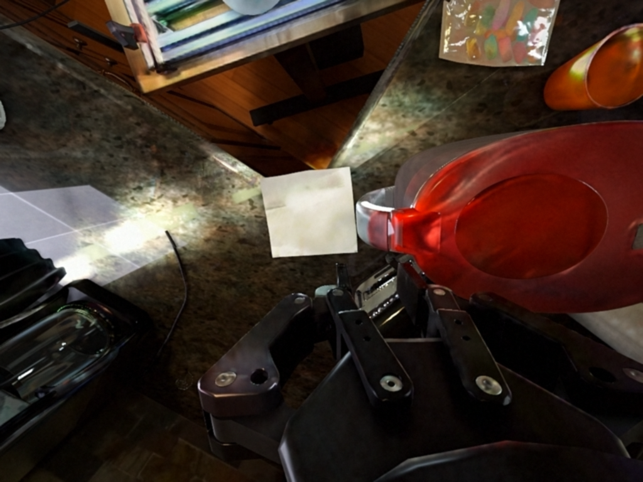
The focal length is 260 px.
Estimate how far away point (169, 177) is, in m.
0.48
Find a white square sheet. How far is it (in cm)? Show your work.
Location: (306, 211)
Edges: (267, 217), (354, 209)
Apparent span = √((354 - 267)² + (217 - 209)²) = 87 px
Real span ≈ 16.0 cm
Depth = focal length × real span / apparent span = 260 × 16.0 / 87 = 47.8 cm
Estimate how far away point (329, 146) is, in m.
1.29
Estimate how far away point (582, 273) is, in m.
0.18
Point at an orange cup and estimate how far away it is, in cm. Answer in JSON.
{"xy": [619, 74], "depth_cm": 31.9}
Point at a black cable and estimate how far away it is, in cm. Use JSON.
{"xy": [185, 280], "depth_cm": 53.5}
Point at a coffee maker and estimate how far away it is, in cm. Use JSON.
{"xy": [37, 437], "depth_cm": 41.5}
